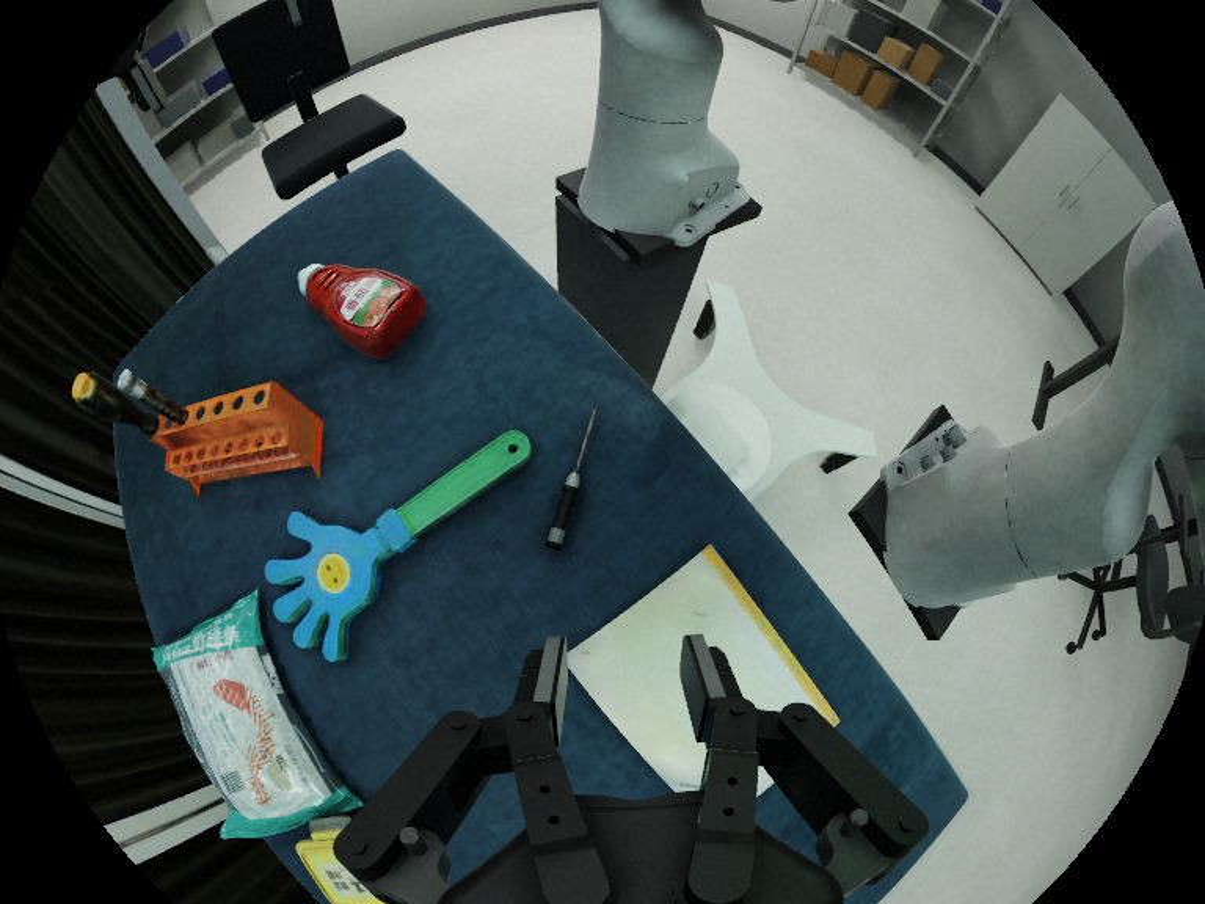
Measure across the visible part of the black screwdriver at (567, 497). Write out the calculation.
Physical span ~ 12.6 cm
Edges: (552, 550), (595, 406)
Span in pixels = sqrt((595 - 552)**2 + (550 - 406)**2) = 150 px
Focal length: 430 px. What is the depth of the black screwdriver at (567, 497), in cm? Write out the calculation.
Depth = focal length * physical span / span in pixels = 430 * 12.6 / 150 = 36.1 cm
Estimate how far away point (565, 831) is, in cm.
6.4
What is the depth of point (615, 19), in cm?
22.3
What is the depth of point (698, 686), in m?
0.120
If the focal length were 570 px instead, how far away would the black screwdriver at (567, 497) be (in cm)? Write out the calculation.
Depth = focal length * physical span / span in pixels = 570 * 12.6 / 150 = 47.9 cm
